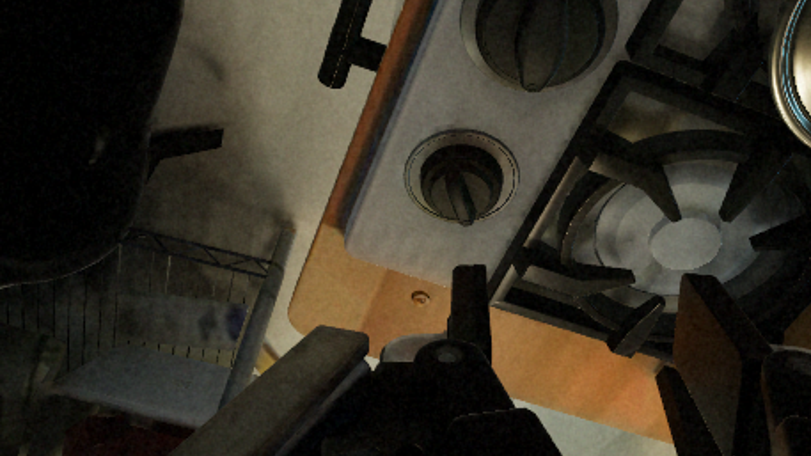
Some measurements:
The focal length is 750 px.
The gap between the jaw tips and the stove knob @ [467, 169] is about 14cm.
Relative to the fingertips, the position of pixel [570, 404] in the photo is lower.
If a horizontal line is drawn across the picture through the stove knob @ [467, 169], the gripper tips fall below it.
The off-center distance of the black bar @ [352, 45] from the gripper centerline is 8cm to the left.
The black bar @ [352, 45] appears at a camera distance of 38cm.
